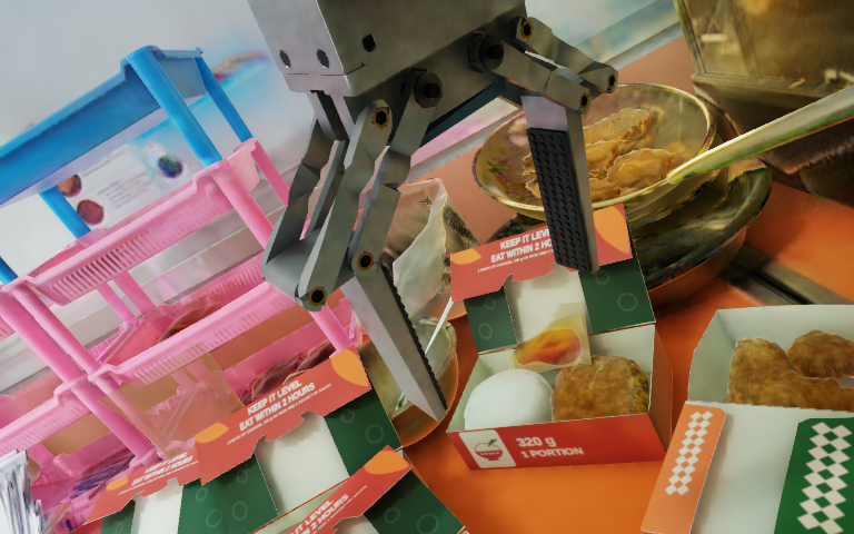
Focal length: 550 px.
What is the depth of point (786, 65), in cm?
55.8
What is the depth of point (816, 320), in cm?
41.3
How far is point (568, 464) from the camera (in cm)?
45.6
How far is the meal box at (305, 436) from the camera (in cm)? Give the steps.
Actual size ≈ 17.9 cm
Endpoints: (213, 489), (378, 395)
Apparent size = √((378 − 213)² + (489 − 395)²) = 190 px
Depth = focal length × actual size / apparent size = 550 × 17.9 / 190 = 51.8 cm
